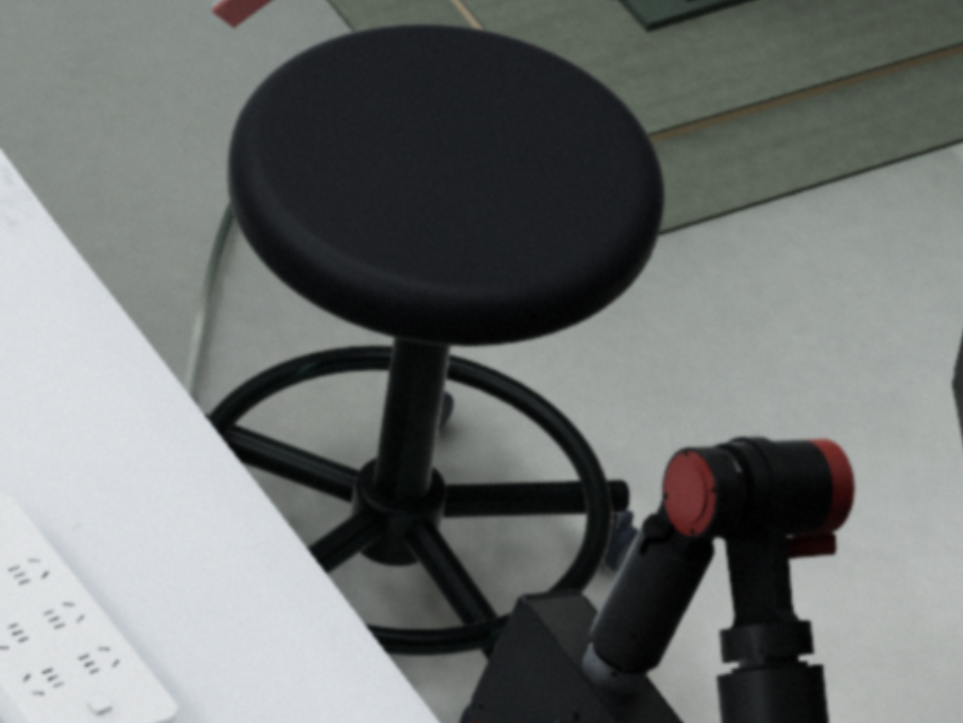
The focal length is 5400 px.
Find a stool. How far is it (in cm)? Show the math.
Pixel: (557, 198)
Endpoints: (405, 655), (457, 24)
Apparent size = √((457 - 405)² + (655 - 24)²) = 633 px
True size ≈ 47.7 cm
Depth = focal length · true size / apparent size = 5400 · 47.7 / 633 = 406.9 cm
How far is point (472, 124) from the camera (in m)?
3.986
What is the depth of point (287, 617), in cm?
334.0
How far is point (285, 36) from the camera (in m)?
4.733
